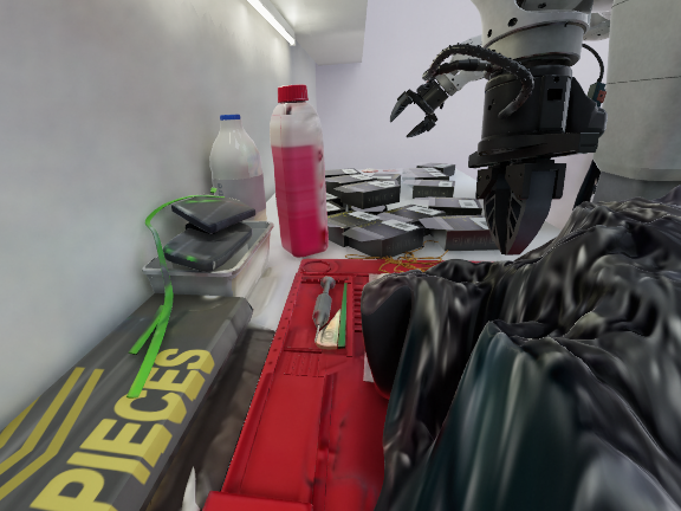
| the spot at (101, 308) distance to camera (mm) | 269 |
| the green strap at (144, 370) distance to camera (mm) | 230 |
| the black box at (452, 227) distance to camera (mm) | 522 |
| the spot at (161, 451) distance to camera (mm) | 185 |
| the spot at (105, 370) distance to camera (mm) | 232 |
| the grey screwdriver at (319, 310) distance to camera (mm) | 332 |
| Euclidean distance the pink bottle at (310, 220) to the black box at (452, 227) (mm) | 215 |
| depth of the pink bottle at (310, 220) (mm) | 484 |
